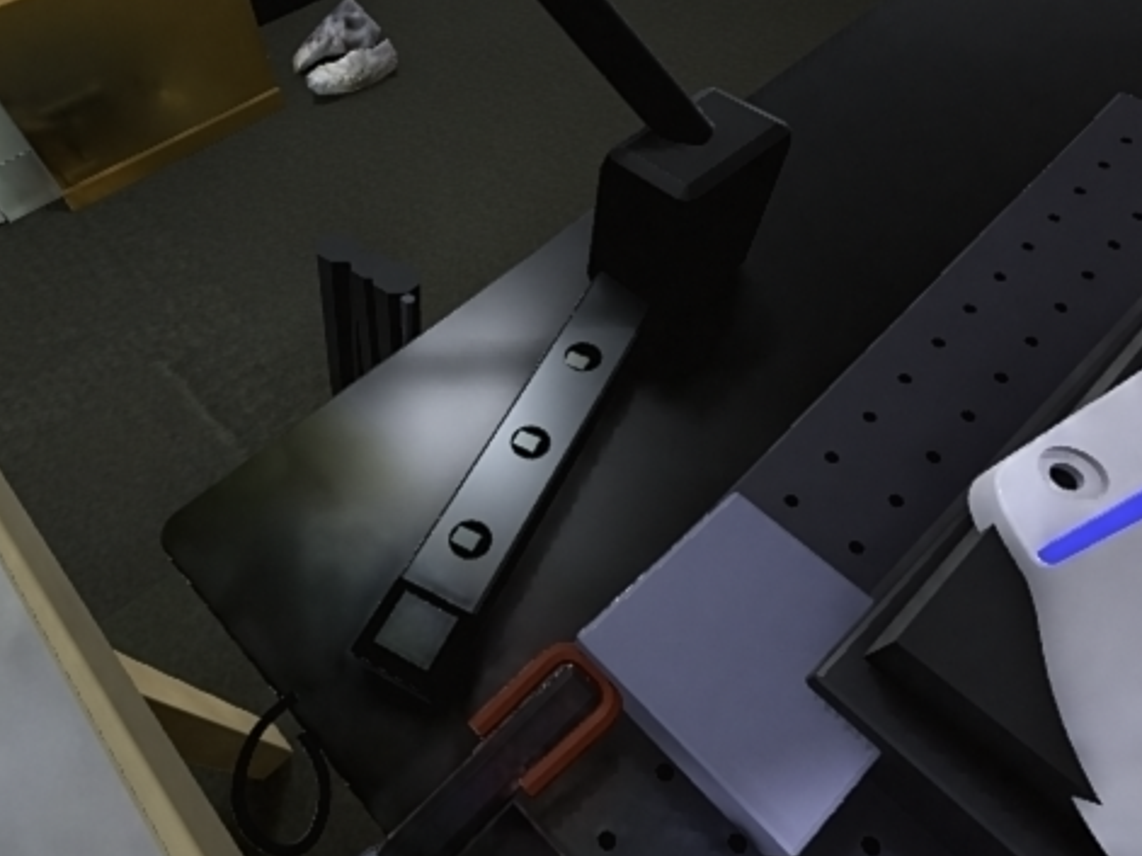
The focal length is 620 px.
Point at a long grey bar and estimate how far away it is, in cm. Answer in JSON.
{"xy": [447, 588], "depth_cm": 21.6}
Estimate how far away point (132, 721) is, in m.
0.20
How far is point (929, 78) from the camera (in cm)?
36.9
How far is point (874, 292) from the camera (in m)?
0.29
